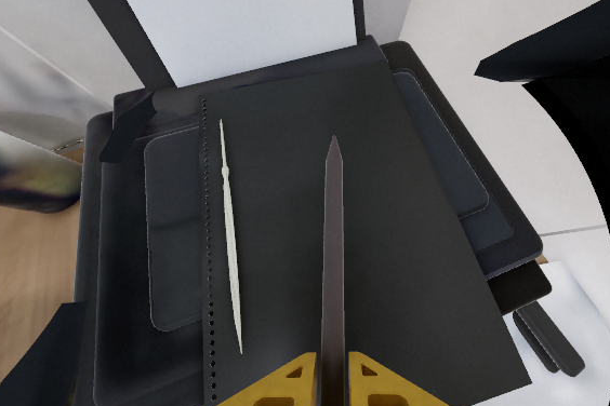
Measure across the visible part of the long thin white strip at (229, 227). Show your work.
True size ~ 19.0 cm
Opposite edges: (220, 119), (240, 350)
Apparent size = sqrt((240 - 220)**2 + (350 - 119)**2) = 232 px
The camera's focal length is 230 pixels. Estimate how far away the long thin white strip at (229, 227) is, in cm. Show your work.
Depth = focal length * true size / apparent size = 230 * 19.0 / 232 = 18.8 cm
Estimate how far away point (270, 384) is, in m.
0.07
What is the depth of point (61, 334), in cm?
1.1
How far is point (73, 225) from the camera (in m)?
0.32
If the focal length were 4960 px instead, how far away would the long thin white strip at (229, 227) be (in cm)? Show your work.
Depth = focal length * true size / apparent size = 4960 * 19.0 / 232 = 406.2 cm
